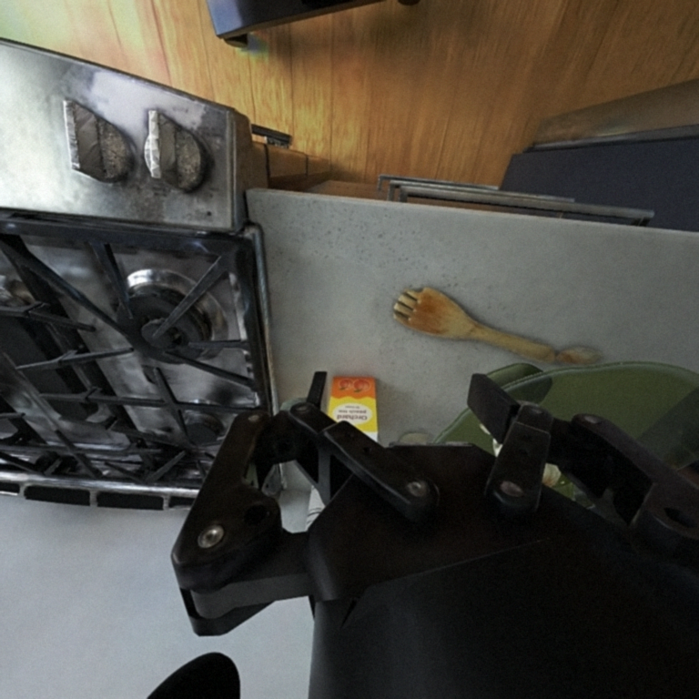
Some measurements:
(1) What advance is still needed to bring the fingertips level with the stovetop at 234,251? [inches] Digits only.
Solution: 5.3
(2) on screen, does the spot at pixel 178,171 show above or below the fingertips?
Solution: above
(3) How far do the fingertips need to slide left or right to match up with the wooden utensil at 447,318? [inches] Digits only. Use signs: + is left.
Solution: -4.0
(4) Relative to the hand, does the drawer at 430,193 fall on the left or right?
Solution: right
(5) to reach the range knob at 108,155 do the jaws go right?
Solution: nope
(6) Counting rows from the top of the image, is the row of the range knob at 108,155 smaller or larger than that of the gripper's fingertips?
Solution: smaller
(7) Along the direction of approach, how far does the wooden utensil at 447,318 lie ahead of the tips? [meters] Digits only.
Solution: 0.181
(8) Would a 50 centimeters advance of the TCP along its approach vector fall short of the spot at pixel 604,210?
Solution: nope
